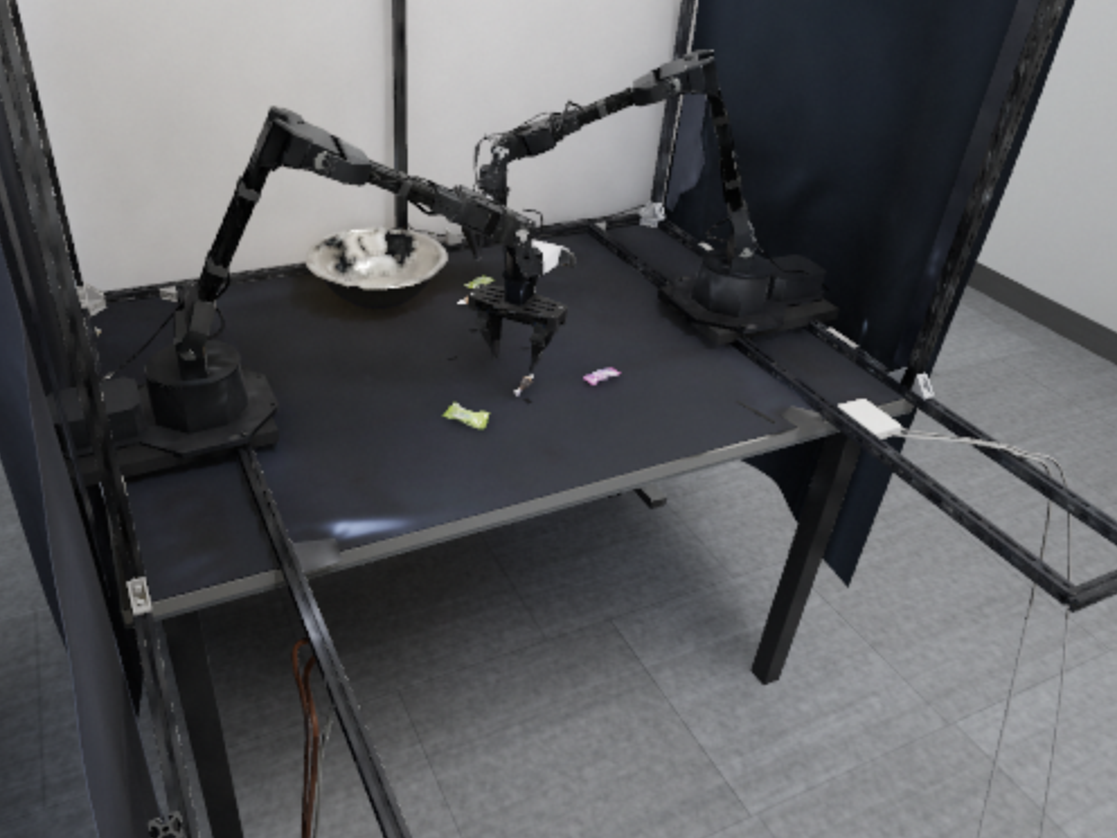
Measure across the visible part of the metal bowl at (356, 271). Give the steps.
Real size ≈ 23.4 cm
Edges: (308, 268), (443, 268)
Size in the image = 443 - 308 = 135 px
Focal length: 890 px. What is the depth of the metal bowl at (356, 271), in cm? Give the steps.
Depth = focal length × real size / size in the image = 890 × 23.4 / 135 = 154.3 cm
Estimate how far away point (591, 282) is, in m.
1.719
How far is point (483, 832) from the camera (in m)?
1.563
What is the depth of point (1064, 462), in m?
2.548
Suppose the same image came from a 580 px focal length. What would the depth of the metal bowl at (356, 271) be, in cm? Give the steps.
Depth = focal length × real size / size in the image = 580 × 23.4 / 135 = 100.5 cm
